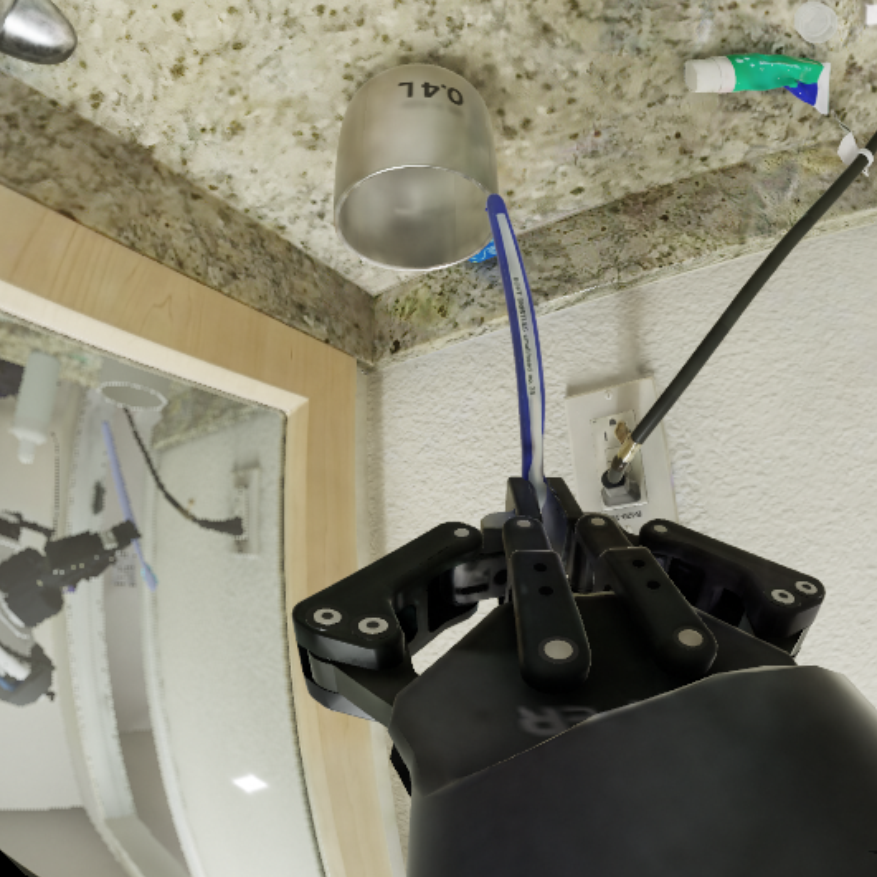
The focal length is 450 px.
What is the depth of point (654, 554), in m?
0.117
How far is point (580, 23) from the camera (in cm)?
19.2
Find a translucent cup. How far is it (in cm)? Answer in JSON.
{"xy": [426, 162], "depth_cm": 16.9}
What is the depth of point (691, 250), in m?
0.294
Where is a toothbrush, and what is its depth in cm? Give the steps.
Position in the image: (527, 369)
Endpoints: (502, 198), (544, 503)
Apparent size = sqrt((544 - 502)**2 + (503 - 198)**2) = 308 px
Actual size ~ 11.6 cm
Distance = focal length * actual size / apparent size = 450 * 11.6 / 308 = 16.9 cm
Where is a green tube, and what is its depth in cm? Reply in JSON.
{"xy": [811, 85], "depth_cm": 19.1}
